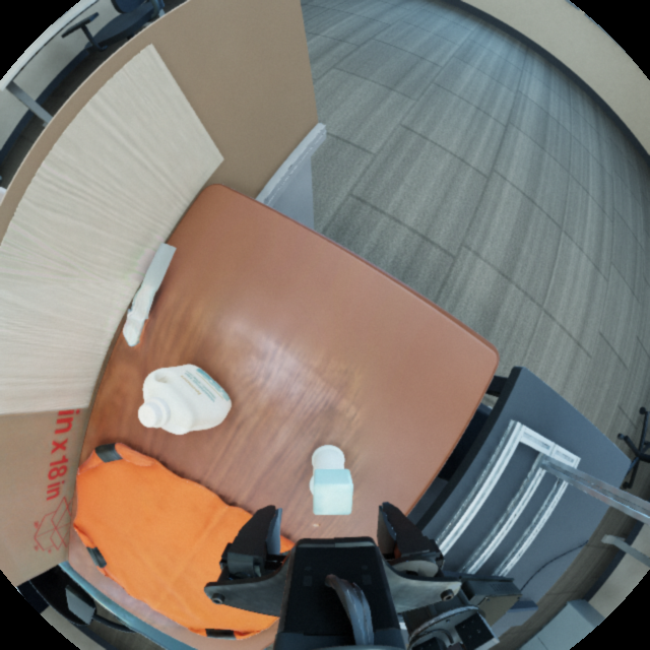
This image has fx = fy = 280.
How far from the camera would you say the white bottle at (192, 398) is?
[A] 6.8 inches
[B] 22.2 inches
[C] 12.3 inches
[A]
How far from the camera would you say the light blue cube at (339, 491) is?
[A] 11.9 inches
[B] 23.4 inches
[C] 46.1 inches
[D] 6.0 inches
[D]
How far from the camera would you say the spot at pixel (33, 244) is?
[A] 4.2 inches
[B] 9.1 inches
[A]
